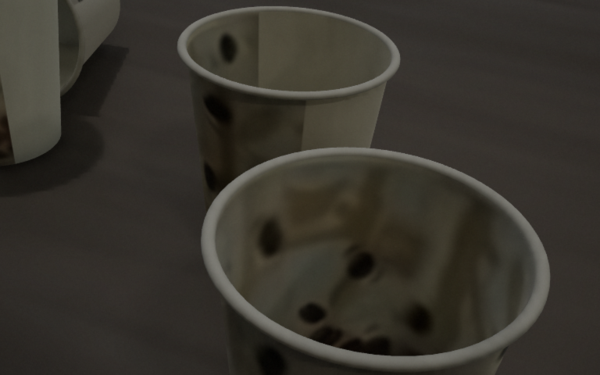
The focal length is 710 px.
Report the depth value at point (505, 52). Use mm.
496 mm
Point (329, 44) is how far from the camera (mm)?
283 mm
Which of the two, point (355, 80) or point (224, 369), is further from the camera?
Point (355, 80)
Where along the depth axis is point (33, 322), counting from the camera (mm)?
255 mm
